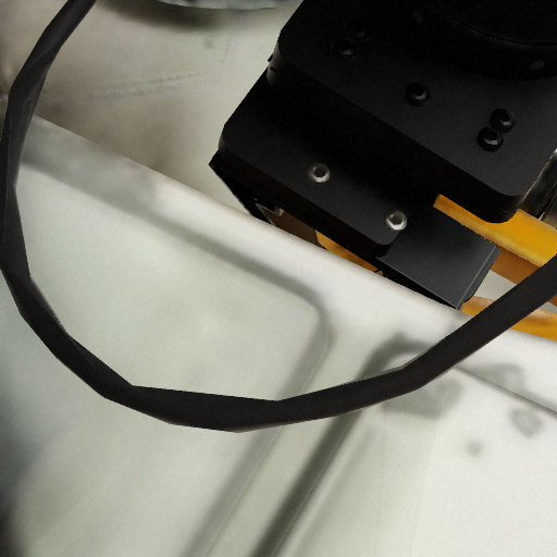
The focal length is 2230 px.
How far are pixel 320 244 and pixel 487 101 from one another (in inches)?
4.05

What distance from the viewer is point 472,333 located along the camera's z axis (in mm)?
369

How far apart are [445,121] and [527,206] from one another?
109 millimetres

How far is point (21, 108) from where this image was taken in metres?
0.482

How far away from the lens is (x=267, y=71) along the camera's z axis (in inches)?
20.14

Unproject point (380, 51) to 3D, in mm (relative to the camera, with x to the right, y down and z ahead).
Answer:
(23, -50, 495)

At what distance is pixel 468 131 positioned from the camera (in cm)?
49.0

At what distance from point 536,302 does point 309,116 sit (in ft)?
0.496

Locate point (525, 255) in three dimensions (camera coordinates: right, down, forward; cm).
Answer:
(6.5, -0.6, 58.4)

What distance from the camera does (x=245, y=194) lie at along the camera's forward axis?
0.528 metres

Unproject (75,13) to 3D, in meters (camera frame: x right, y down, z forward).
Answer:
(-0.046, -0.060, 0.504)

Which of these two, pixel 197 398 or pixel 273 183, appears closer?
pixel 197 398

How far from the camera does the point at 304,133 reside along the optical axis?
0.506 metres

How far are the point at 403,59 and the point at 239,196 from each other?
56 mm

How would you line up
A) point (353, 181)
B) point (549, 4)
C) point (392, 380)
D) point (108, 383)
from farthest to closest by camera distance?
point (353, 181), point (549, 4), point (108, 383), point (392, 380)

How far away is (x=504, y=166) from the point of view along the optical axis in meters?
0.488

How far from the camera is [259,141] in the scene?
0.503 meters

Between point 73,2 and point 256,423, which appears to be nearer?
point 256,423

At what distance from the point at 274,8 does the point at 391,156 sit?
152mm

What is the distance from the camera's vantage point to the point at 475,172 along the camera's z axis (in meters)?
0.486

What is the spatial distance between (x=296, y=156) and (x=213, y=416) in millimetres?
125

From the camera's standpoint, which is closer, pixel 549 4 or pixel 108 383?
pixel 108 383

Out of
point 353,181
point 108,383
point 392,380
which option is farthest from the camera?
point 353,181
